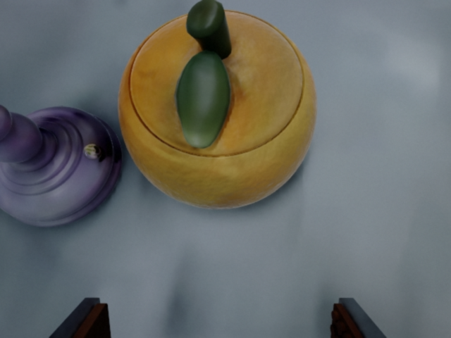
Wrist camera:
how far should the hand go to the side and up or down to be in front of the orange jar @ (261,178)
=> right 2 centimeters and up 4 centimeters
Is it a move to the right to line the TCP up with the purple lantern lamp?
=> no
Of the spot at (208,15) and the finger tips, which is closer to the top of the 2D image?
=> the spot at (208,15)
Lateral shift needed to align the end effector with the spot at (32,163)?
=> left 10 centimeters
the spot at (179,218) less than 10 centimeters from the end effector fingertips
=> yes
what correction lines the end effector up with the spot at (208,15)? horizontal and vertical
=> left 0 centimeters and up 10 centimeters
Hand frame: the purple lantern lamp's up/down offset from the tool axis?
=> up 4 centimeters
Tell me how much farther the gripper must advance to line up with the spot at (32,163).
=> 5 centimeters
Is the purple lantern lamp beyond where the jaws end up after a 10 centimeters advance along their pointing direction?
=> no
